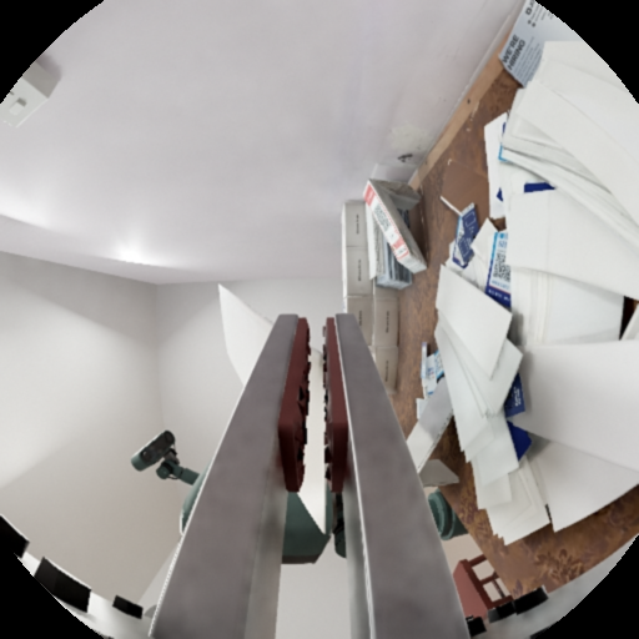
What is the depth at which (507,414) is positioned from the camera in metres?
0.240

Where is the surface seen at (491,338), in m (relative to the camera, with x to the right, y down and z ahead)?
(0.210, 0.024, 0.278)

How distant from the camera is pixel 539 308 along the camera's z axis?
208 mm

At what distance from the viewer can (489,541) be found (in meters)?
0.236

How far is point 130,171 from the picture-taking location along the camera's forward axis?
0.508 metres

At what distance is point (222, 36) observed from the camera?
0.661ft

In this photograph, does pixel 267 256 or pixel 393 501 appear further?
pixel 267 256

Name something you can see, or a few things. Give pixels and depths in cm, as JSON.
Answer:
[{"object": "white sheets", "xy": [570, 176], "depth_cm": 13.5}]

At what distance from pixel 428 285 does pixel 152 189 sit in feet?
2.724

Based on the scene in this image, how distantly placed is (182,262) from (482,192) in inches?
71.15

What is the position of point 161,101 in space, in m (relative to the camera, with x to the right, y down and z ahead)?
(-0.290, -0.400, 0.307)

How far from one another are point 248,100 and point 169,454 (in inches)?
31.91

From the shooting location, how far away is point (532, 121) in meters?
0.159

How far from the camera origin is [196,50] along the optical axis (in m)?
0.216

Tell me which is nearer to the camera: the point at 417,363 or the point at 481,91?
the point at 481,91

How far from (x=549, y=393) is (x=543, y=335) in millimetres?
60

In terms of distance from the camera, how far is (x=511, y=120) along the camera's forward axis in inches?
7.67

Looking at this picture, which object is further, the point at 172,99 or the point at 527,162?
the point at 172,99
